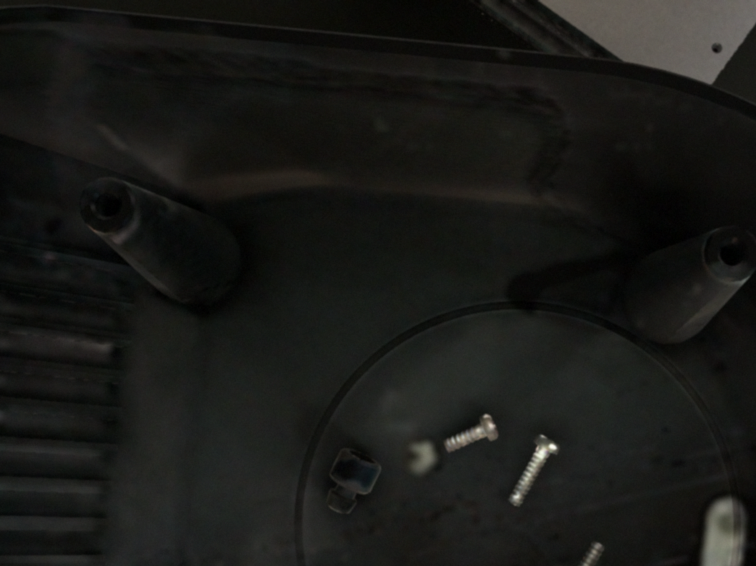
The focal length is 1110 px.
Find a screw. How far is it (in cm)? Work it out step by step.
Location: (487, 427)
Edges: (446, 448), (494, 424)
Size in pixels = √((494 - 446)² + (448 - 424)²) = 54 px
Physical size ≈ 1.1 cm
Distance = focal length × physical size / size in pixels = 1110 × 1.1 / 54 = 22.6 cm
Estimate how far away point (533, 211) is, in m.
0.223
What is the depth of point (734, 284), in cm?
17.1
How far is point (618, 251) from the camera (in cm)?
22.4
